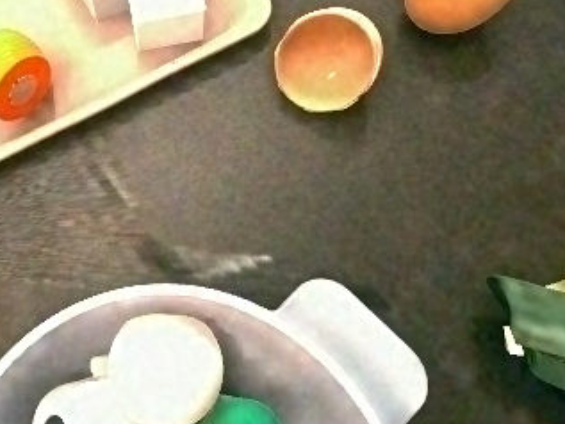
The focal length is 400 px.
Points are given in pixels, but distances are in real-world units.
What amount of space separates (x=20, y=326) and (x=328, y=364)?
0.12 meters

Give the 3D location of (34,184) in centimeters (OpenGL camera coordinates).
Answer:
(-12.0, 1.3, -15.9)

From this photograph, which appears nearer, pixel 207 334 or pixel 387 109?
pixel 207 334

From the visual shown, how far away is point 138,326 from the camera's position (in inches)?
4.61

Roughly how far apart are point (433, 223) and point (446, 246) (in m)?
0.01

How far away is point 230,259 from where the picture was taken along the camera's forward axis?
173mm

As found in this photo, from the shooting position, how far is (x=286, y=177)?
0.19 metres

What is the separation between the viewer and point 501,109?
0.23 metres

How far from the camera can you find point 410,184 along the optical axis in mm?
204

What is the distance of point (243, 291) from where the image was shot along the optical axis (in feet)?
0.56

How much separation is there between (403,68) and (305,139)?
63 mm

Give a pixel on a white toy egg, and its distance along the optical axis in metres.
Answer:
[163, 371], 0.111 metres

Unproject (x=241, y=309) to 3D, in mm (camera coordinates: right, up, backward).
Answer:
(-15, -27, -114)

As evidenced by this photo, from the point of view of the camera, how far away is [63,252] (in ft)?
0.50

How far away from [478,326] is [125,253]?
140mm

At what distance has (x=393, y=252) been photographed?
0.628 ft
